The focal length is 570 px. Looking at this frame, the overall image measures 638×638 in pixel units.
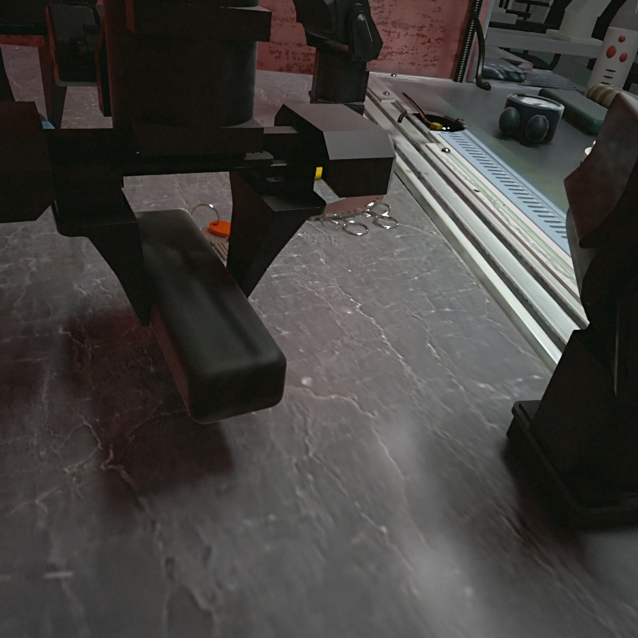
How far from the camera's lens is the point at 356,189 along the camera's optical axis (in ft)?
0.851

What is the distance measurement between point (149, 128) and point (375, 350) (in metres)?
0.189

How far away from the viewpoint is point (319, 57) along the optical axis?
70.7cm

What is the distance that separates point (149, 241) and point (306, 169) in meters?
0.093

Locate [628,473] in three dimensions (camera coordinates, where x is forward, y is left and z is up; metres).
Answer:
(0.237, -0.130, -0.065)

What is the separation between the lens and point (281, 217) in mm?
252

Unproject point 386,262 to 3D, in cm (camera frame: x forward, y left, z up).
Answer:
(43.8, -5.2, 4.4)

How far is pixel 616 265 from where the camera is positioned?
187mm

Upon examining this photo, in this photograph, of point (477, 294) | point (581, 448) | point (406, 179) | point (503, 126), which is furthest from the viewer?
point (503, 126)

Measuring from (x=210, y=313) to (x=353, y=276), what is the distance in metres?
0.182

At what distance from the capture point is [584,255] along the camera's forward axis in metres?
0.201

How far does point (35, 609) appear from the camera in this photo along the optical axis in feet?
0.650

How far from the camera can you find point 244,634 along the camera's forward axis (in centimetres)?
19.9

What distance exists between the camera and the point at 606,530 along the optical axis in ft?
0.828

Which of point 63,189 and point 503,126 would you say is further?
point 503,126

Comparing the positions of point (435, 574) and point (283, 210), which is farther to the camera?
point (283, 210)

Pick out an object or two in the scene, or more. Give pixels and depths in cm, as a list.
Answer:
- long dark block [193,336]: 23.6 cm
- water bottle [622,50]: 99.4 cm
- dark teal cylinder [545,117]: 73.5 cm

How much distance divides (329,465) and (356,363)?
0.260 ft
